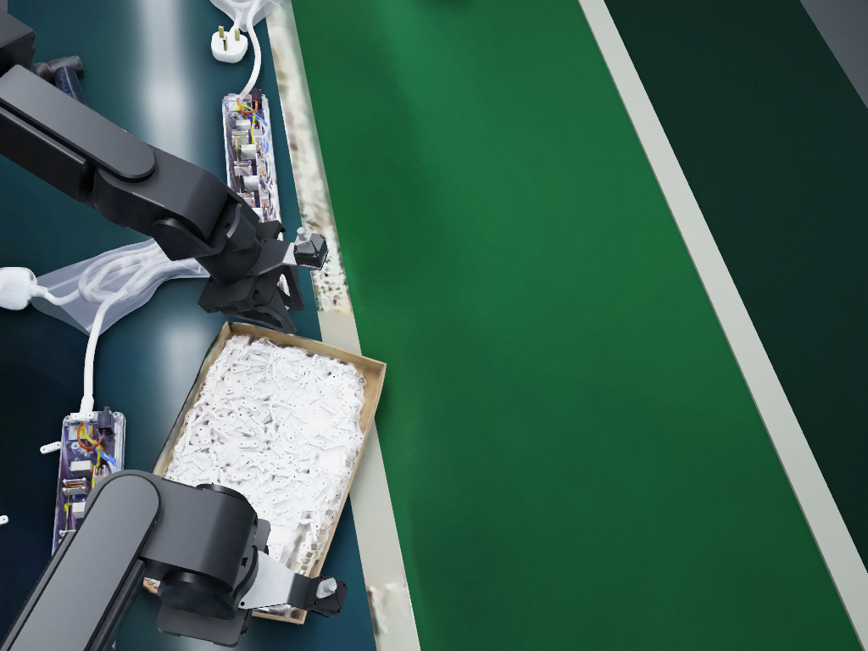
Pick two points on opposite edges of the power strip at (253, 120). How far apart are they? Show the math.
Physical size: about 6.2 cm
Edge pixels: (223, 124), (270, 119)
Apparent size = sqrt((270 - 223)^2 + (124 - 119)^2) = 47 px
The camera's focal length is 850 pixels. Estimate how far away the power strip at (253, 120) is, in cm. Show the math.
Distance = focal length * physical size / apparent size = 850 * 6.2 / 47 = 112.1 cm
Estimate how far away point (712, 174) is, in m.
1.220
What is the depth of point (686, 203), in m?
1.184
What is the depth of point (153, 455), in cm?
89.7
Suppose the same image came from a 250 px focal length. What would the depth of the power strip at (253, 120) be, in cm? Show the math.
Distance = focal length * physical size / apparent size = 250 * 6.2 / 47 = 33.0 cm
